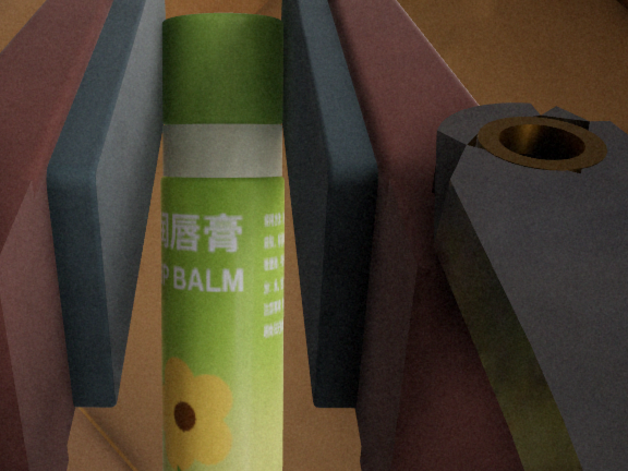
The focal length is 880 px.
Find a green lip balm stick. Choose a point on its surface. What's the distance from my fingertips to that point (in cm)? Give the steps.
Where the fingertips would meet: pixel (223, 27), depth ≈ 10.7 cm
Green lip balm stick: pixel (227, 109), depth ≈ 9.9 cm
Ahead = object depth − fingertip depth = 9.9 − 10.7 = -0.8 cm
Right of the fingertips ≈ 0.0 cm
Down from the fingertips ≈ 1.1 cm
Straight-line distance = √(ahead² + right² + down²) = √((-0.8)² + 0.0² + 1.1²) = 1.4 cm
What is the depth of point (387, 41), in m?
0.07
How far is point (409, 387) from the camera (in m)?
0.05
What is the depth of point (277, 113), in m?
0.10
